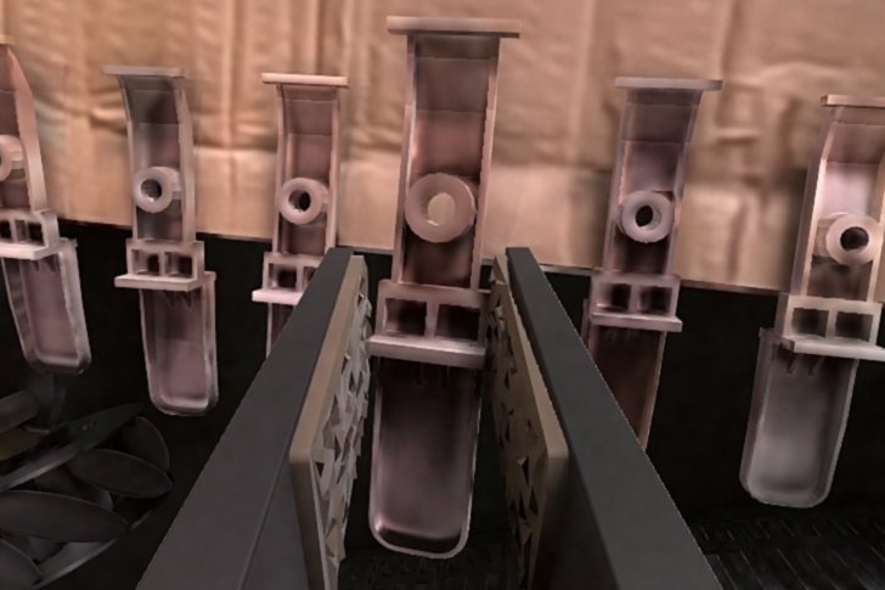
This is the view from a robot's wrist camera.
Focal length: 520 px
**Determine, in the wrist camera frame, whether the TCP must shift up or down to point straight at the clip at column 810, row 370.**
down

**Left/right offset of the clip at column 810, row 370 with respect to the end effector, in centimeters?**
right by 10 centimetres

